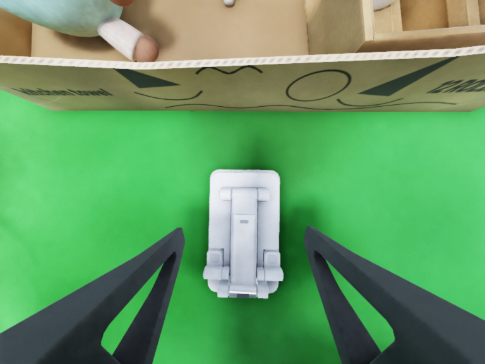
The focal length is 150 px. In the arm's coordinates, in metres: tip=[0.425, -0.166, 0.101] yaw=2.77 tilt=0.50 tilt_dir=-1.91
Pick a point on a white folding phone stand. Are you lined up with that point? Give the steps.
White folding phone stand: at (246, 214)
Going straight down, the gripper lands at: (244, 224)
Offset right in the picture ≈ 0.002 m
Offset up in the picture ≈ 0.008 m
Picture right, in the arm's axes = (cos(yaw), sin(yaw)) = (cos(2.77), sin(2.77)) = (-0.932, 0.363)
Picture up, in the arm's axes = (-sin(yaw), cos(yaw)) = (-0.363, -0.932)
Move = offset right × picture right + offset up × picture up = 0.002 × (-0.932, 0.363) + 0.008 × (-0.363, -0.932) = (-0.005, -0.007) m
New position = tip + move = (0.425, -0.166) + (-0.005, -0.007) = (0.420, -0.173) m
Length of the move = √((-0.005)² + (-0.007)²) = 0.009 m
Lined up (within 0.02 m)? 0.009 < 0.02, so yes
